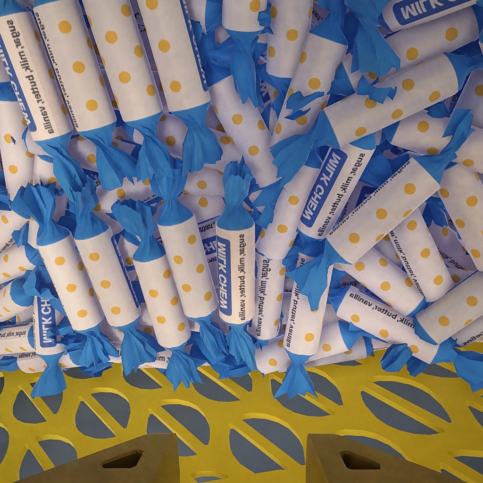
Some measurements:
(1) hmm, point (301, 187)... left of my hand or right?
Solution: Right
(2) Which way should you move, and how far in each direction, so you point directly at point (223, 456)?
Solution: 1 centimeter to the left, 7 centimeters down
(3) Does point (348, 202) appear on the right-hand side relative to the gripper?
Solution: Yes
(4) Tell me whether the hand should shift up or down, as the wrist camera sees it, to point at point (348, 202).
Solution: Up
